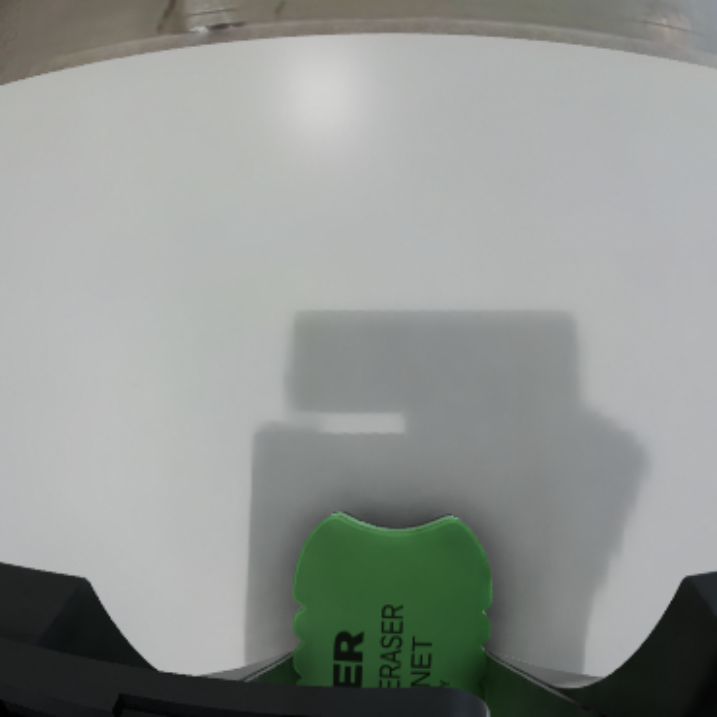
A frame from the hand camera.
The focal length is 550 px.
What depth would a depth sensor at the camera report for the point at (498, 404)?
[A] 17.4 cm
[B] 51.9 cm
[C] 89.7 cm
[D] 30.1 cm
A
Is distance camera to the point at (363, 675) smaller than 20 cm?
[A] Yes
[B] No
A
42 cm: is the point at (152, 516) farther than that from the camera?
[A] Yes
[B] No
B
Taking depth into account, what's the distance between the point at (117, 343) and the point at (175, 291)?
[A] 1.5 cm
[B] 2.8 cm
B
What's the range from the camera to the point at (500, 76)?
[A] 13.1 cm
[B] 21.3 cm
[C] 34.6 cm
B
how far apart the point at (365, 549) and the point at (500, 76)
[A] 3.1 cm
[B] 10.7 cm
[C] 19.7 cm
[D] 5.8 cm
C
